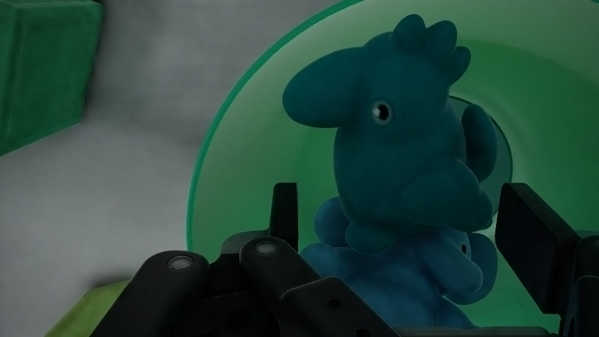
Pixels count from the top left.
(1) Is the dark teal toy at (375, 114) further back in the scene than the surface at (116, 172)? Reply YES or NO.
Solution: NO
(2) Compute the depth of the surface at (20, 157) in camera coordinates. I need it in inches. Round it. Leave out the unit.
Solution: 10
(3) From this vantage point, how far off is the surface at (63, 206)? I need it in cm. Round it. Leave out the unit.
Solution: 25
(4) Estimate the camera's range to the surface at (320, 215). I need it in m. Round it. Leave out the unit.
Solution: 0.21
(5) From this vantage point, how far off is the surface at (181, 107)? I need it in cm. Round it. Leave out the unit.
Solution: 23
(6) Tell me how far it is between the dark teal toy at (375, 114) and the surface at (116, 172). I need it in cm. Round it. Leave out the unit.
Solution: 14
